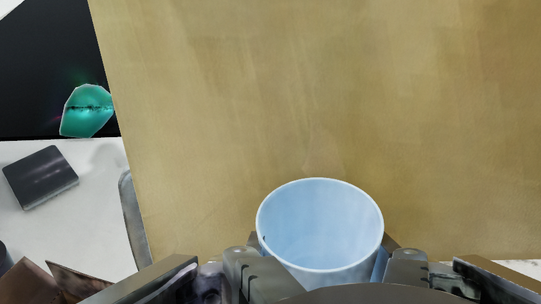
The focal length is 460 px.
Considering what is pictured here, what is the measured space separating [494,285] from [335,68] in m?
0.110

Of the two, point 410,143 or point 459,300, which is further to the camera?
point 410,143

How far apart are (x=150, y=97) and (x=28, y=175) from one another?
1170 millimetres

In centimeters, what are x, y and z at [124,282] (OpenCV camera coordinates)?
(-4.0, 3.6, 12.8)

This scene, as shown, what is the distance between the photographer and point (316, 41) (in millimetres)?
193

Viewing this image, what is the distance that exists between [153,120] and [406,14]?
122 millimetres

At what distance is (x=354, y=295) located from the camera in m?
0.061

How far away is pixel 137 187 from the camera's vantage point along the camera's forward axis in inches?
9.49

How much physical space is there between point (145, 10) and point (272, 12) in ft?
0.167

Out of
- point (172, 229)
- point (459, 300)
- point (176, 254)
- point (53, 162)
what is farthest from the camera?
point (53, 162)

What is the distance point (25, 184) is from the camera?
1194mm

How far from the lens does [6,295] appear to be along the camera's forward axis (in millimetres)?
717

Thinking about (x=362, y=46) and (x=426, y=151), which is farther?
(x=426, y=151)

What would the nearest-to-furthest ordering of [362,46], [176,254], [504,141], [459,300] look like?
[459,300], [176,254], [362,46], [504,141]

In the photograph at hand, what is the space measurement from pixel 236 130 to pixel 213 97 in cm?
2.1

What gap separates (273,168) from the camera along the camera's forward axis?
0.770ft

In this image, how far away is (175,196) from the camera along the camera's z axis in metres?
0.245

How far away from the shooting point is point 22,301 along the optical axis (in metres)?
0.729

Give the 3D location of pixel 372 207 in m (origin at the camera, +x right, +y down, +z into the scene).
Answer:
(0.040, 0.022, 0.180)

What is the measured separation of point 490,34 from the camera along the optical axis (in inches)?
7.54

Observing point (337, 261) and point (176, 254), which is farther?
point (337, 261)

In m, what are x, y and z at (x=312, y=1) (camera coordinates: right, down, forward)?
(0.017, -0.061, 0.183)

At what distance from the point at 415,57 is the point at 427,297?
0.512 feet
